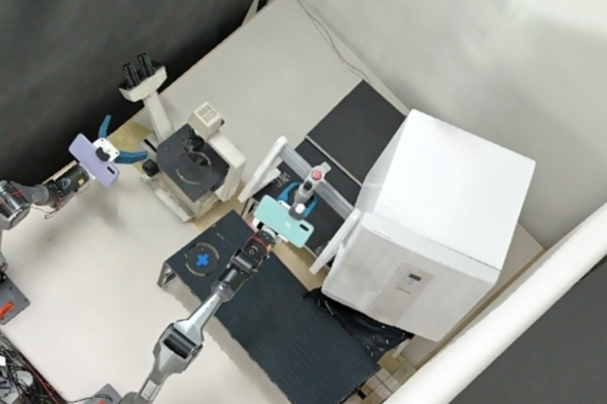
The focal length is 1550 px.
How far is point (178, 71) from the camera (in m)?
4.736
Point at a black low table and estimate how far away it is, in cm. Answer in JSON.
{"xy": [302, 357], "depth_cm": 408.3}
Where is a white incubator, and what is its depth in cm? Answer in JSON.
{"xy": [445, 174], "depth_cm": 378.8}
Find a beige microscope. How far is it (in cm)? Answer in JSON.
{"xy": [169, 189], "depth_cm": 434.1}
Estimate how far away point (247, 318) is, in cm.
409.7
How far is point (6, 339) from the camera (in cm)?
419.0
